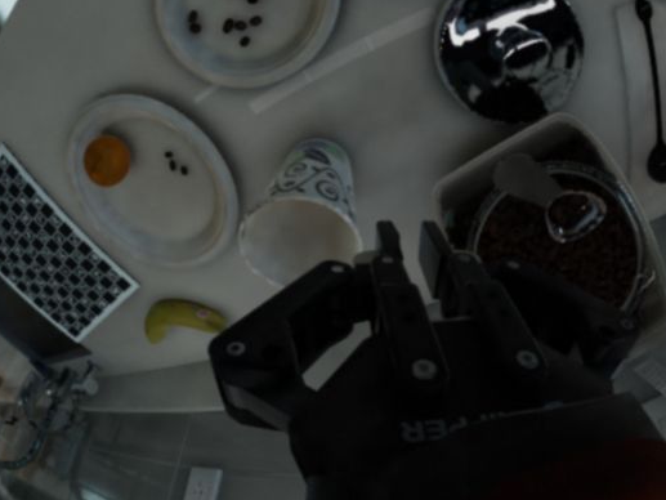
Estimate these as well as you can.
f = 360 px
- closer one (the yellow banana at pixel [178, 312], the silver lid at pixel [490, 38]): silver lid
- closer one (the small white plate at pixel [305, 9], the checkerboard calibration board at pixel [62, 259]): small white plate
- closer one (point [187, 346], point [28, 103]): point [28, 103]
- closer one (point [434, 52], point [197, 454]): point [434, 52]
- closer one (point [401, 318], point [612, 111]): point [401, 318]
